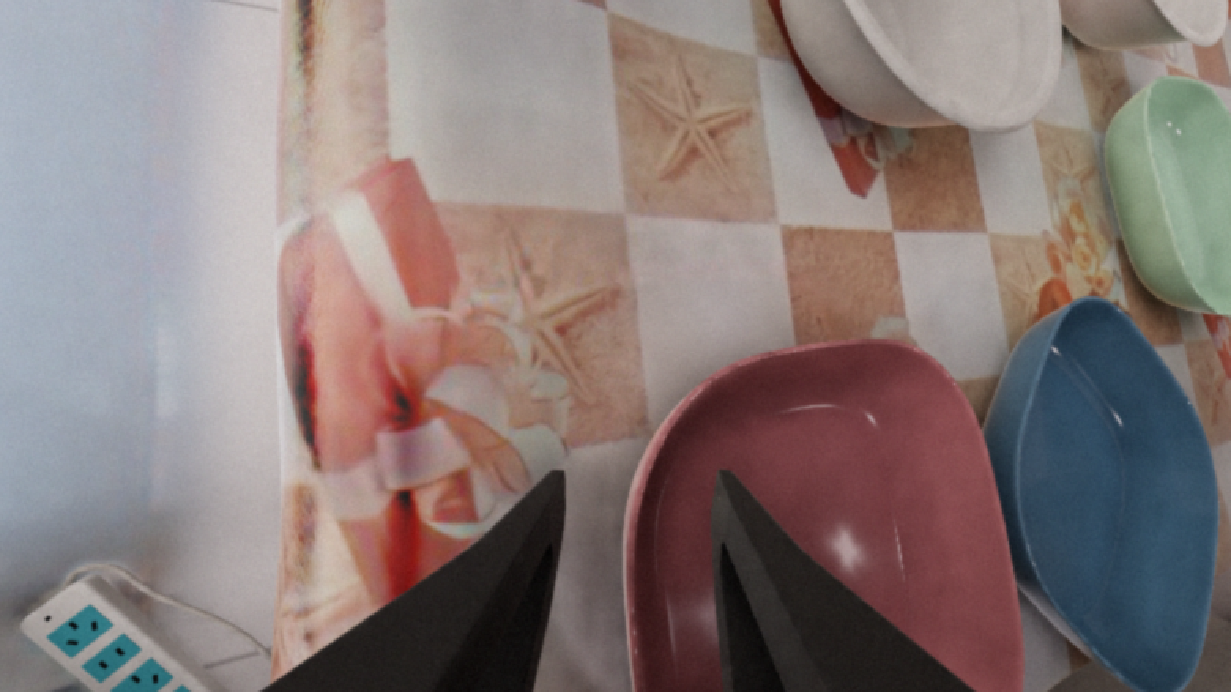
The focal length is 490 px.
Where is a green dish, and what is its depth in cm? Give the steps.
Position in the image: (1179, 241)
Edges: (1153, 80), (1217, 315)
Size in pixels = √((1217 − 1153)² + (315 − 80)²) = 244 px
Actual size ≈ 14.4 cm
Depth = focal length × actual size ÷ size in pixels = 490 × 14.4 ÷ 244 = 28.9 cm
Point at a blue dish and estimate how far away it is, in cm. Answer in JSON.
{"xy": [1102, 479], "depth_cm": 24.2}
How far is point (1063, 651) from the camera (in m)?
0.21
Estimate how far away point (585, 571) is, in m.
0.13
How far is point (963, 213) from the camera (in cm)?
23.1
